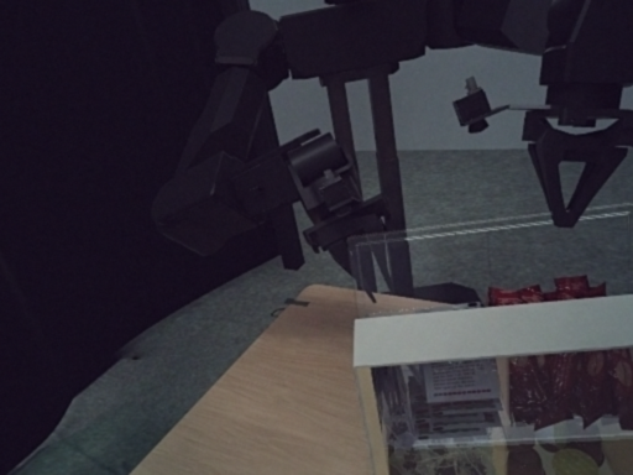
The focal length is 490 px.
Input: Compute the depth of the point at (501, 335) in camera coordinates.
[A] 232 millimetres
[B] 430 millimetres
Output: B
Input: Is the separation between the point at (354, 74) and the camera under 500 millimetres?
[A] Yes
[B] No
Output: B
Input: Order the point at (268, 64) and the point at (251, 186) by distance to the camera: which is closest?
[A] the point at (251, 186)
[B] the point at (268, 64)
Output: A
